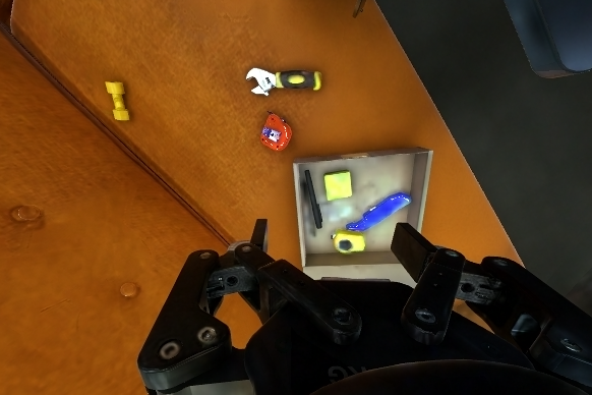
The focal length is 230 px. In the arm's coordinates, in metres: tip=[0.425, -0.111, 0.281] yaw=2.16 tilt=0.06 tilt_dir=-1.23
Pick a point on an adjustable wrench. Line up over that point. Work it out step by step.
Adjustable wrench: at (302, 79)
Where the gripper would land: (311, 162)
Error right in the image ~ -0.024 m
Error up in the image ~ 0.135 m
Image right, in the arm's axes = (cos(yaw), sin(yaw)) = (cos(2.16), sin(2.16)) = (-0.556, 0.831)
Image up, in the arm's axes = (-sin(yaw), cos(yaw)) = (-0.831, -0.556)
Move = error right * image right + error up * image up = -0.024 * (-0.556, 0.831) + 0.135 * (-0.831, -0.556) = (-0.099, -0.095) m
Target = tip + move = (0.425, -0.111) + (-0.099, -0.095) = (0.326, -0.206) m
Length of the move = sqrt((-0.099)**2 + (-0.095)**2) = 0.137 m
Lined up before moving (within 0.02 m)? 0.137 >= 0.02, so no
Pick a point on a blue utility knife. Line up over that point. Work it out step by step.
Blue utility knife: at (387, 205)
Where the gripper would land: (311, 162)
Error right in the image ~ 0.165 m
Error up in the image ~ -0.086 m
Image right, in the arm's axes = (cos(yaw), sin(yaw)) = (cos(2.16), sin(2.16)) = (-0.556, 0.831)
Image up, in the arm's axes = (-sin(yaw), cos(yaw)) = (-0.831, -0.556)
Move = error right * image right + error up * image up = 0.165 * (-0.556, 0.831) + (-0.086) * (-0.831, -0.556) = (-0.020, 0.185) m
Target = tip + move = (0.425, -0.111) + (-0.020, 0.185) = (0.405, 0.074) m
Length of the move = sqrt((-0.020)**2 + 0.185**2) = 0.186 m
Lined up before moving (within 0.02 m)? 0.186 >= 0.02, so no
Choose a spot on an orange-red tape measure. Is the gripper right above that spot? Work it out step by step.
Orange-red tape measure: at (275, 125)
Where the gripper would land: (311, 162)
Error right in the image ~ -0.070 m
Error up in the image ~ 0.061 m
Image right, in the arm's axes = (cos(yaw), sin(yaw)) = (cos(2.16), sin(2.16)) = (-0.556, 0.831)
Image up, in the arm's axes = (-sin(yaw), cos(yaw)) = (-0.831, -0.556)
Move = error right * image right + error up * image up = -0.070 * (-0.556, 0.831) + 0.061 * (-0.831, -0.556) = (-0.012, -0.092) m
Target = tip + move = (0.425, -0.111) + (-0.012, -0.092) = (0.413, -0.203) m
Length of the move = sqrt((-0.012)**2 + (-0.092)**2) = 0.093 m
Lined up (within 0.02 m)? 0.093 >= 0.02, so no
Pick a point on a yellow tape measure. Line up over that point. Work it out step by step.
Yellow tape measure: at (345, 243)
Where the gripper would land: (311, 162)
Error right in the image ~ 0.092 m
Error up in the image ~ -0.181 m
Image right, in the arm's axes = (cos(yaw), sin(yaw)) = (cos(2.16), sin(2.16)) = (-0.556, 0.831)
Image up, in the arm's axes = (-sin(yaw), cos(yaw)) = (-0.831, -0.556)
Move = error right * image right + error up * image up = 0.092 * (-0.556, 0.831) + (-0.181) * (-0.831, -0.556) = (0.099, 0.177) m
Target = tip + move = (0.425, -0.111) + (0.099, 0.177) = (0.524, 0.066) m
Length of the move = sqrt(0.099**2 + 0.177**2) = 0.203 m
Lined up before moving (within 0.02 m)? 0.203 >= 0.02, so no
